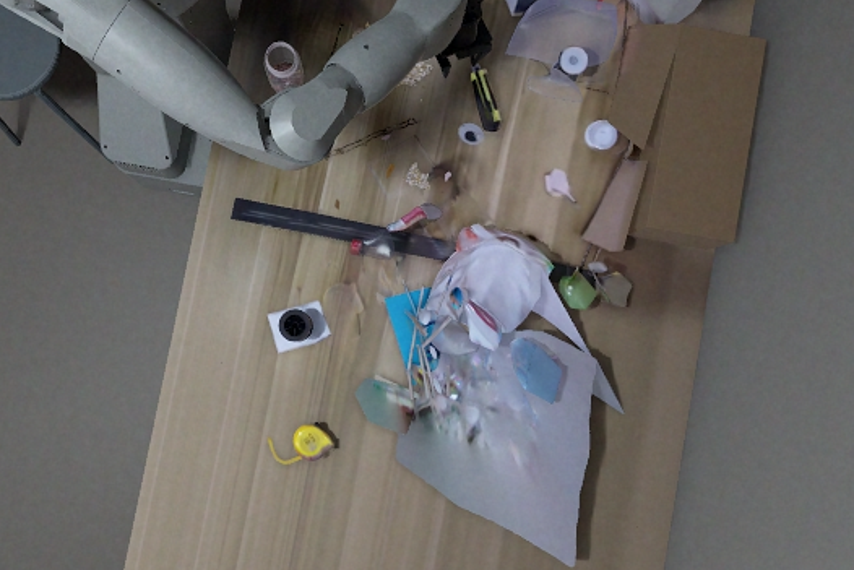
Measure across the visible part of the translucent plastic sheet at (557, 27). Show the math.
Real size ≈ 20.9 cm
Edges: (521, 20), (615, 39)
Size in the image = √((615 - 521)² + (39 - 20)²) = 96 px
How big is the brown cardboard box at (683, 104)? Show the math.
Real size ≈ 44.0 cm
Edges: (657, 239), (699, 27)
Size in the image = √((699 - 657)² + (239 - 27)²) = 216 px
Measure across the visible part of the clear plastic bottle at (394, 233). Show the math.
Real size ≈ 17.3 cm
Edges: (368, 256), (431, 203)
Size in the image = √((431 - 368)² + (256 - 203)²) = 82 px
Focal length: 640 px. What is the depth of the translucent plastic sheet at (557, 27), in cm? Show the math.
Distance from the camera = focal length × real size / size in the image = 640 × 20.9 / 96 = 139.3 cm
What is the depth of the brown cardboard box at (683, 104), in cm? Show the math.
Distance from the camera = focal length × real size / size in the image = 640 × 44.0 / 216 = 130.4 cm
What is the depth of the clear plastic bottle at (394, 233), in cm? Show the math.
Distance from the camera = focal length × real size / size in the image = 640 × 17.3 / 82 = 135.0 cm
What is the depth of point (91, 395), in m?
2.15
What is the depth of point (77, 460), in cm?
214.1
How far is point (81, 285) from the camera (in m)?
2.18
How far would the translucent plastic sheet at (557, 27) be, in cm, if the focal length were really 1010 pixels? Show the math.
Distance from the camera = focal length × real size / size in the image = 1010 × 20.9 / 96 = 219.9 cm
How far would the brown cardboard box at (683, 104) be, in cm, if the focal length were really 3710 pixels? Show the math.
Distance from the camera = focal length × real size / size in the image = 3710 × 44.0 / 216 = 755.7 cm
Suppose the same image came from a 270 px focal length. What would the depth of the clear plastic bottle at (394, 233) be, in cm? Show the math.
Distance from the camera = focal length × real size / size in the image = 270 × 17.3 / 82 = 57.0 cm
